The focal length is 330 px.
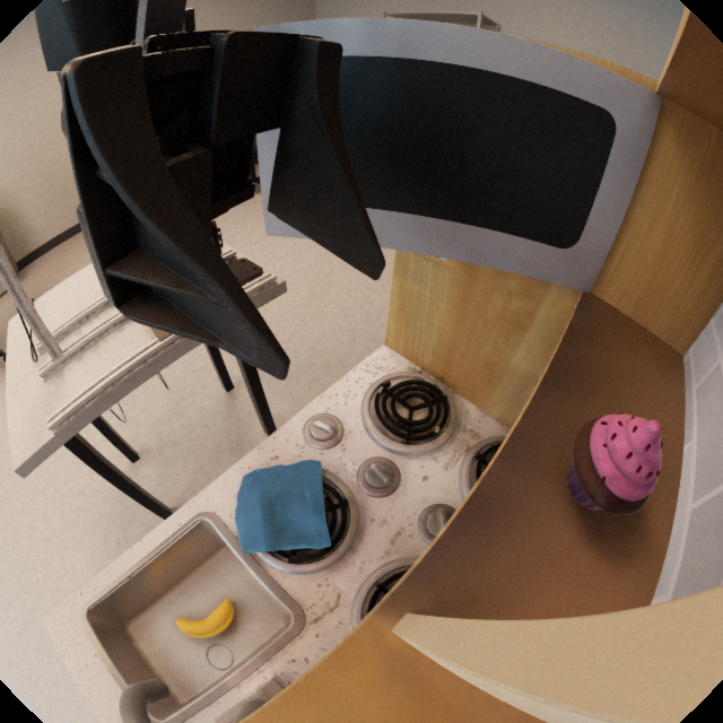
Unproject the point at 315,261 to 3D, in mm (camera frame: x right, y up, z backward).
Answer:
(-260, 569, -1817)

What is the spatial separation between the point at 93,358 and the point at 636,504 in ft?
2.053

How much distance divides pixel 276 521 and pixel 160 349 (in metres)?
0.284

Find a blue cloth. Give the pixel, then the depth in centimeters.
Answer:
(267, 504), 32.9 centimeters

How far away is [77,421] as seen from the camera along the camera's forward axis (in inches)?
13.22

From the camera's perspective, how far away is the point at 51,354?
358mm

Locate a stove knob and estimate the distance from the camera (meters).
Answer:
(382, 477), 0.370 meters

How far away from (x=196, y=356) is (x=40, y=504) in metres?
0.959

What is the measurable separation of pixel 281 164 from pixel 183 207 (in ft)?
0.286

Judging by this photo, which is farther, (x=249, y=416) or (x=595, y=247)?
(x=249, y=416)

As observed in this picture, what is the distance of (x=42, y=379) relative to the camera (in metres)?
0.369

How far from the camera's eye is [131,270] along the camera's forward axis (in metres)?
0.095

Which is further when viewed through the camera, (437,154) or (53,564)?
(53,564)

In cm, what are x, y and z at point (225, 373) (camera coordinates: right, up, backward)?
(-49.2, -4.3, -113.1)

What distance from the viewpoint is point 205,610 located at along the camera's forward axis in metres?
0.309

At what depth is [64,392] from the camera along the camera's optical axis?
1.171 ft

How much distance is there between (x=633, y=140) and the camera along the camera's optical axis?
147 millimetres

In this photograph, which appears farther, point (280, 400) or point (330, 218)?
point (280, 400)

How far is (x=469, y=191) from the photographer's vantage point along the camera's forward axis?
22.3cm

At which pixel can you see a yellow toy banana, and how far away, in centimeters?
[202,630], 27.2 centimeters
